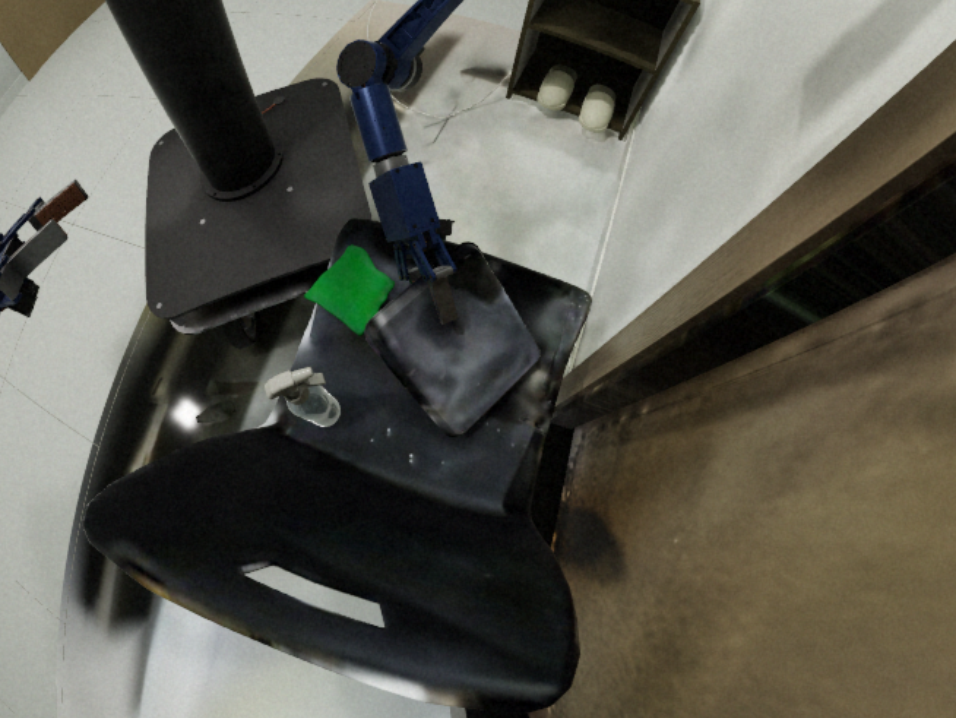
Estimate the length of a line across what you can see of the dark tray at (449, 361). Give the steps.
Real size ≈ 18.5 cm
Edges: (404, 386), (508, 298)
Apparent size = sqrt((508 - 404)^2 + (386 - 298)^2) = 136 px
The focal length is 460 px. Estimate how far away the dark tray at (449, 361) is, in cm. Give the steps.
Depth = focal length * real size / apparent size = 460 * 18.5 / 136 = 62.6 cm
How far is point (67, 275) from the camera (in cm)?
99.4
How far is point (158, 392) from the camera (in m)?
1.000
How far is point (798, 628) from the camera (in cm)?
29.5
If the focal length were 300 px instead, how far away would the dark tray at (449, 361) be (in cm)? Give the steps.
Depth = focal length * real size / apparent size = 300 * 18.5 / 136 = 40.8 cm
